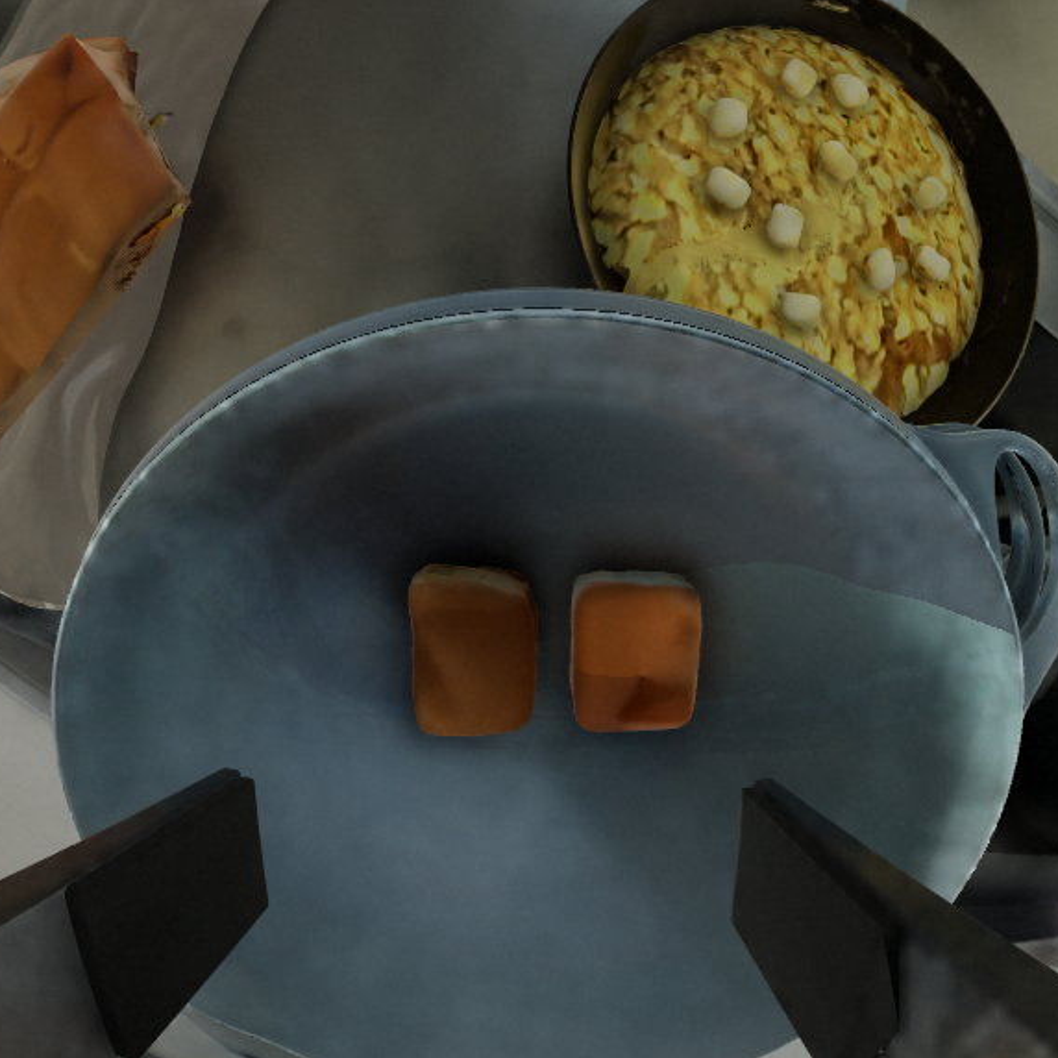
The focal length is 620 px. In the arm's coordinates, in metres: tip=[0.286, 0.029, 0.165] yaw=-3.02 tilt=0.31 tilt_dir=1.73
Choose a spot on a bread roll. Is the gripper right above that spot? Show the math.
Bread roll: at (620, 616)
Going straight down, the gripper lands at: (514, 537)
Offset right in the image ≈ 0.050 m
Offset up in the image ≈ -0.027 m
Image right, in the arm's axes = (cos(yaw), sin(yaw)) = (cos(-3.02), sin(-3.02)) = (-0.993, -0.121)
Image up, in the arm's axes = (-sin(yaw), cos(yaw)) = (0.121, -0.993)
Move = offset right * image right + offset up * image up = 0.050 * (-0.993, -0.121) + (-0.027) * (0.121, -0.993) = (-0.053, 0.021) m
Target = tip + move = (0.286, 0.029) + (-0.053, 0.021) = (0.233, 0.050) m
Length of the move = sqrt((-0.053)^2 + 0.021^2) = 0.057 m
Lined up (within 0.02 m)? 0.057 >= 0.02, so no
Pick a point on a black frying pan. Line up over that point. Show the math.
Black frying pan: at (1012, 228)
Going straight down, the gripper lands at: (514, 537)
Offset right in the image ≈ 0.289 m
Offset up in the image ≈ 0.185 m
Image right, in the arm's axes = (cos(yaw), sin(yaw)) = (cos(-3.02), sin(-3.02)) = (-0.993, -0.121)
Image up, in the arm's axes = (-sin(yaw), cos(yaw)) = (0.121, -0.993)
Move = offset right * image right + offset up * image up = 0.289 * (-0.993, -0.121) + 0.185 * (0.121, -0.993) = (-0.265, -0.219) m
Target = tip + move = (0.286, 0.029) + (-0.265, -0.219) = (0.021, -0.190) m
Length of the move = sqrt((-0.265)^2 + (-0.219)^2) = 0.344 m
Already lined up (within 0.02 m)? 0.344 >= 0.02, so no
